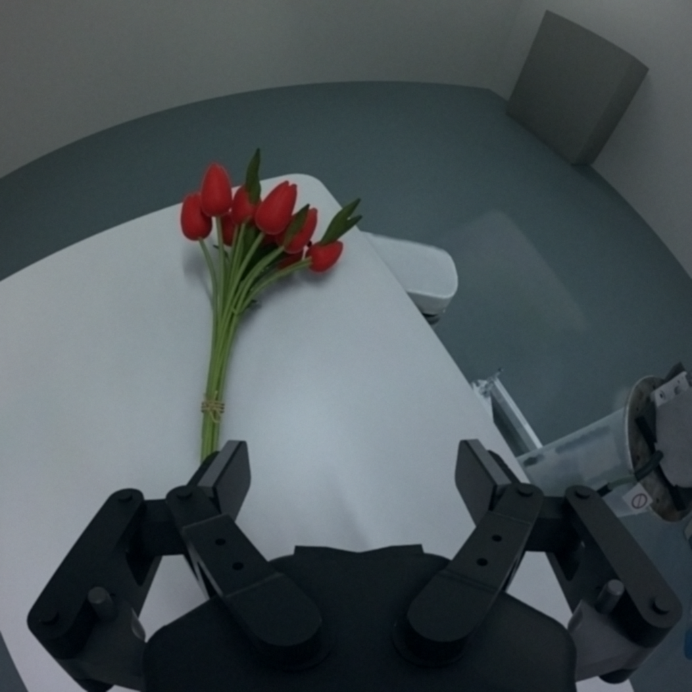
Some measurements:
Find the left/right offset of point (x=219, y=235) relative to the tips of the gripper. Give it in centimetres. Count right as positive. -12.3
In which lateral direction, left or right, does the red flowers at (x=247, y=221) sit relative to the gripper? left
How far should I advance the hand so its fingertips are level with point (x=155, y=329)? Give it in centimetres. 20.8
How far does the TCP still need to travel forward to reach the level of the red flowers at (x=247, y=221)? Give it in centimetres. 20.5
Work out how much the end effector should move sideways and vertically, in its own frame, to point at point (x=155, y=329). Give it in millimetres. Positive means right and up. (-207, 24)
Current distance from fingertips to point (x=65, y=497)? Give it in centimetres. 30.6
